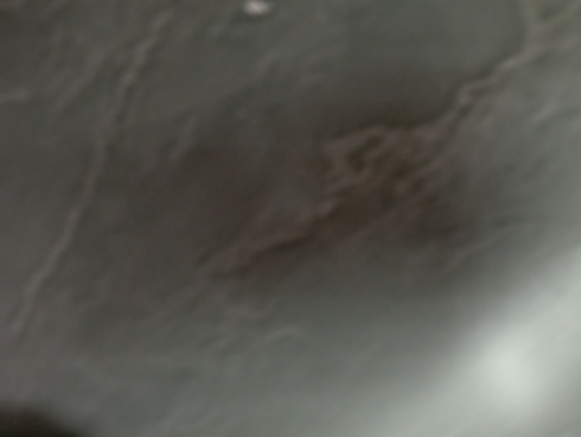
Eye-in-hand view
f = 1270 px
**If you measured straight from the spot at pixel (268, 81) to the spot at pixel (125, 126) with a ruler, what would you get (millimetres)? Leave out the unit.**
14

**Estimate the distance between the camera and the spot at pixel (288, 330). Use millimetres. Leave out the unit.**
128

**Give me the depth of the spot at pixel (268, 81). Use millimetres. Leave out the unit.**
114

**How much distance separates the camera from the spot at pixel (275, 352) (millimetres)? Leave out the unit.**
130

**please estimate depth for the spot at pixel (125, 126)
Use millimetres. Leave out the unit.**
117

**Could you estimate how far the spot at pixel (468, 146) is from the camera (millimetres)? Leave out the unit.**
116

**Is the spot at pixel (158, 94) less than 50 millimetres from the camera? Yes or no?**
No.

